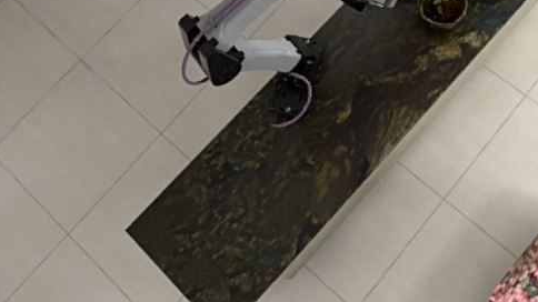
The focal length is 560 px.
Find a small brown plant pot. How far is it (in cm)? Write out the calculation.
Position in the image: (446, 6)
Edges: (416, 0), (466, 0)
Size in the image = 466 - 416 = 50 px
Real size: about 11.9 cm
Distance = focal length * real size / size in the image = 560 * 11.9 / 50 = 133.3 cm
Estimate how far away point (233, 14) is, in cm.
92.6
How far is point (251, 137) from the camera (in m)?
1.346
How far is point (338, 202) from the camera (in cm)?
128.0
